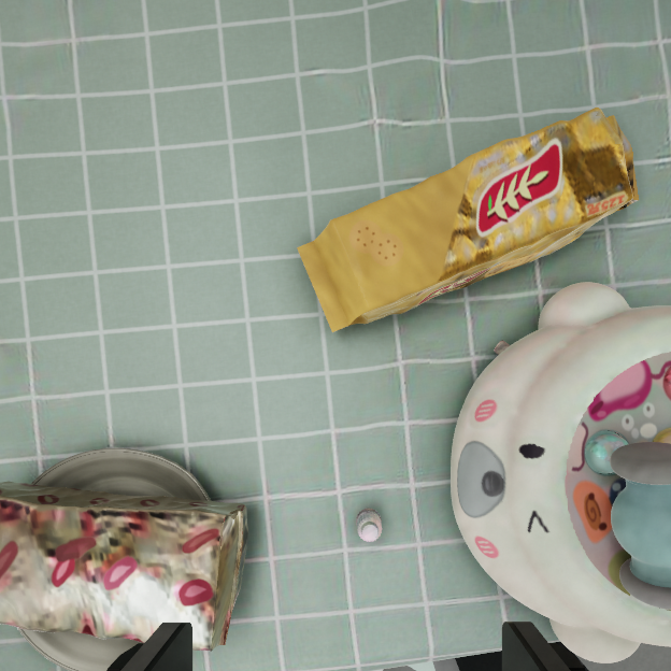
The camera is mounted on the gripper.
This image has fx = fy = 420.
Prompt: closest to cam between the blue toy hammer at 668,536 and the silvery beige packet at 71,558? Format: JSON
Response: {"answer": "blue toy hammer"}

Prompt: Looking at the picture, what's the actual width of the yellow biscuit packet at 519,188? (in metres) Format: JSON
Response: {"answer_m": 0.067}

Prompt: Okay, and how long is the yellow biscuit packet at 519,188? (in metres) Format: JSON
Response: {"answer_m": 0.190}

